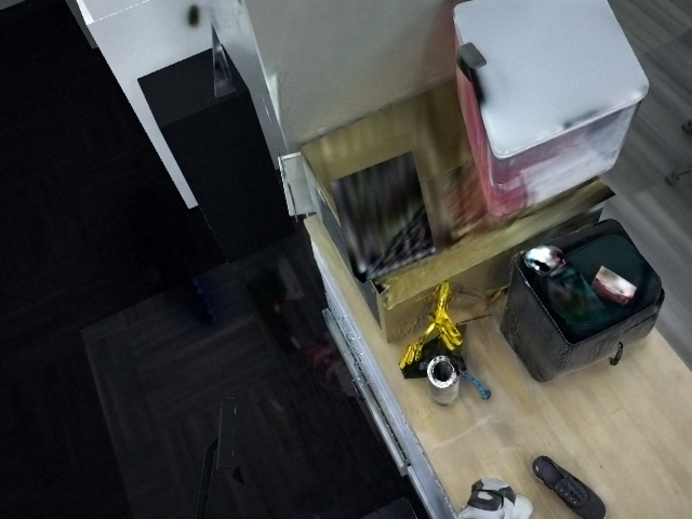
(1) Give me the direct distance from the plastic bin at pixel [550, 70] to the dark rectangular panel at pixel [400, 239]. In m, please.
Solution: 0.6
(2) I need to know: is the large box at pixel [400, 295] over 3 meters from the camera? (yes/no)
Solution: No.
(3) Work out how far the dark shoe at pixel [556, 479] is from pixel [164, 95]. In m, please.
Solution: 2.0
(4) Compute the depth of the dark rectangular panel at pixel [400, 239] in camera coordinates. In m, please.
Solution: 2.0
